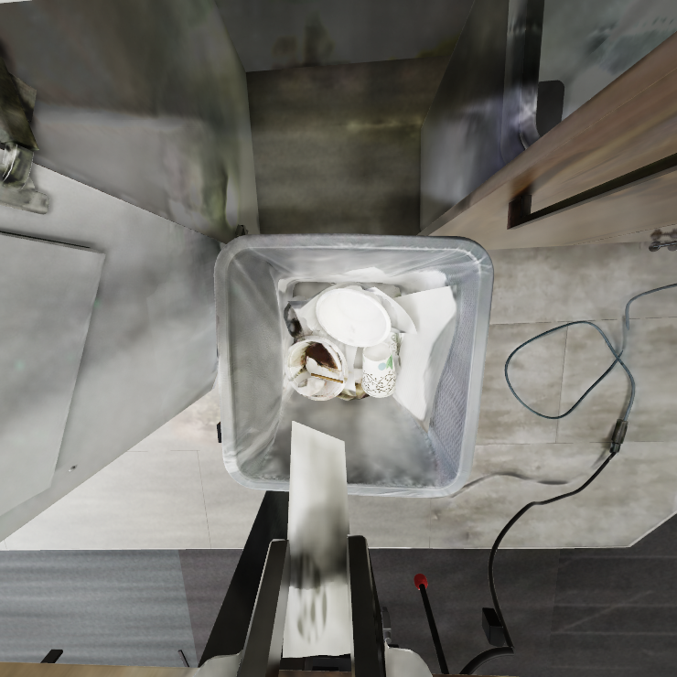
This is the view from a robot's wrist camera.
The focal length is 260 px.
Tell me the distance from the viewpoint to the paper bowl located at 365,325. Answer in cm. Leave out the unit.
57.1
Kindly provide the distance between the paper bowl located at 365,325 and the spot at pixel 368,623. Answer in cm. Leave out the unit.
51.4
The paper sheet located at 438,315 vs the spot at pixel 526,550, which is nearer the lens?
paper sheet located at 438,315
Report the depth value at the spot at pixel 411,85. Answer in cm. Leave out the unit.
78.7
The spot at pixel 616,341 or the paper cup located at 381,381: which one is nearer the camera?
paper cup located at 381,381
